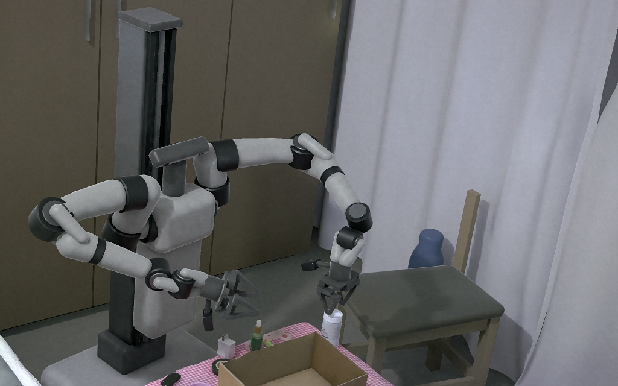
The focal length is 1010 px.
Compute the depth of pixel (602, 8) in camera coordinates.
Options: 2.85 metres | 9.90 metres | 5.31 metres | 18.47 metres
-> 2.85 metres
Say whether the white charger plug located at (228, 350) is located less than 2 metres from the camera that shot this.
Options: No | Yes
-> No
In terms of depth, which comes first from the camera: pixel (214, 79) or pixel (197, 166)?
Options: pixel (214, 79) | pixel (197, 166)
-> pixel (197, 166)
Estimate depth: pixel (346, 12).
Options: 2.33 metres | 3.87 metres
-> 3.87 metres
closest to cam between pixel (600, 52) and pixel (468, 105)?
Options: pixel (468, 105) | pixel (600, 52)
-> pixel (600, 52)
